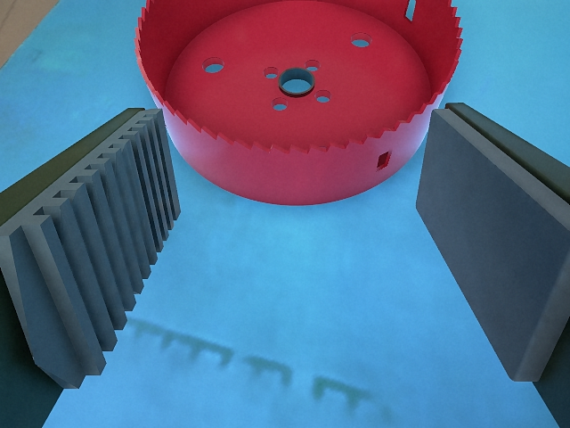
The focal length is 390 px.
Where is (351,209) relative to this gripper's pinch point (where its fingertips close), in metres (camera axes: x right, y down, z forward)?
(0.022, 0.009, 0.059)

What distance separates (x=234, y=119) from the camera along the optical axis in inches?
6.24

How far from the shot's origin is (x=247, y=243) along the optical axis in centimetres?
13.7

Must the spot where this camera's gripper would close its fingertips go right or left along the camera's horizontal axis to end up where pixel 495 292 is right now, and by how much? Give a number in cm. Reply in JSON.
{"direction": "right", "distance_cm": 2.7}

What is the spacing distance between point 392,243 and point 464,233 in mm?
74

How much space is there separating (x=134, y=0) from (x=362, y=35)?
0.120 meters

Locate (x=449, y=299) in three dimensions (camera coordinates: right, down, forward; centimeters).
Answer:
(5.3, 2.8, 12.6)

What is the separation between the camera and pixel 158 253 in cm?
13.7

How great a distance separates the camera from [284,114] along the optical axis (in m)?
0.159

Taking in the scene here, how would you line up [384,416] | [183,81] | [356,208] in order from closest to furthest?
[384,416] < [356,208] < [183,81]

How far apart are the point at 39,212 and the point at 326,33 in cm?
16.8

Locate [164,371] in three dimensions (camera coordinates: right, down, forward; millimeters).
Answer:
(-37, 48, 119)

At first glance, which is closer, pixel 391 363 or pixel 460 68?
pixel 391 363

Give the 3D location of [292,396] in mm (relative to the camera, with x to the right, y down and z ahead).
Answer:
(2, 54, 115)

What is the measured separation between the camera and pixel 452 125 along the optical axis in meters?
0.067

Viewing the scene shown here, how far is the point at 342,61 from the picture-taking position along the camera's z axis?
0.566 feet

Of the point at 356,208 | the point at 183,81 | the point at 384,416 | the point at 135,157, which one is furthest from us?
the point at 183,81

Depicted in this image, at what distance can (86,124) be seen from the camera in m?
0.165

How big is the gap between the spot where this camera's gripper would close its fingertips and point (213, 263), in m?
0.064

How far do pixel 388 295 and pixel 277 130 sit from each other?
2.99 inches

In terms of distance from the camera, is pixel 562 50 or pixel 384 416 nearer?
pixel 384 416

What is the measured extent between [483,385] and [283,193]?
85 millimetres

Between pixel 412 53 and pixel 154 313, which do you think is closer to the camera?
pixel 154 313

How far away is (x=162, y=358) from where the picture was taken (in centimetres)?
12.0

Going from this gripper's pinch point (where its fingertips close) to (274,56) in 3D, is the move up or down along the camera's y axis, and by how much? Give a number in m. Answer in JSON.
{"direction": "up", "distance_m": 0.060}

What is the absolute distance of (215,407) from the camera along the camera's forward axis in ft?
0.373

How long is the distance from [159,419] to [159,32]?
14.1cm
